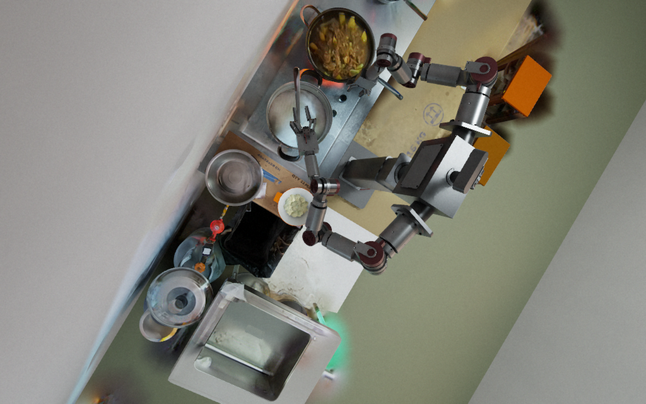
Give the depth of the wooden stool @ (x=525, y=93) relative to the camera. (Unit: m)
2.37
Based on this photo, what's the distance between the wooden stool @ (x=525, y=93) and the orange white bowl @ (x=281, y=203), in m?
1.92
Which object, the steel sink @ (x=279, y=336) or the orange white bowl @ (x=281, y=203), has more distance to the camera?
steel sink
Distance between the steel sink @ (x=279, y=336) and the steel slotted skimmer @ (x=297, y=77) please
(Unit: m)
1.51
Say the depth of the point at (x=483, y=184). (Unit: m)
2.39
